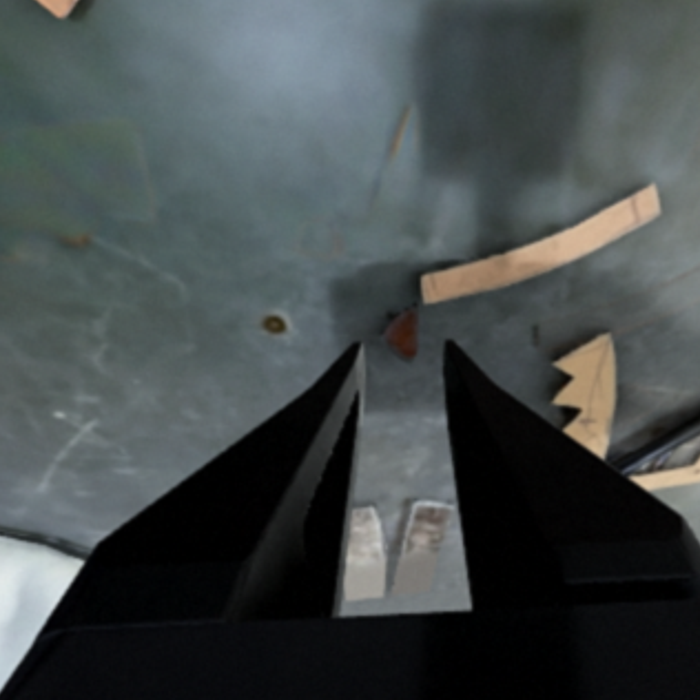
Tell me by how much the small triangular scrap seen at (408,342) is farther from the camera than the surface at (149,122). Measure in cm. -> About 4.0 cm.
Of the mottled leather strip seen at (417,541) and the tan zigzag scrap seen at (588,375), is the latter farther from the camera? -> No
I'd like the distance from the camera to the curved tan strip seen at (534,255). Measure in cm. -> I'd estimate 11.0 cm.
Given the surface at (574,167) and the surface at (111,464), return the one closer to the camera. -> It's the surface at (574,167).
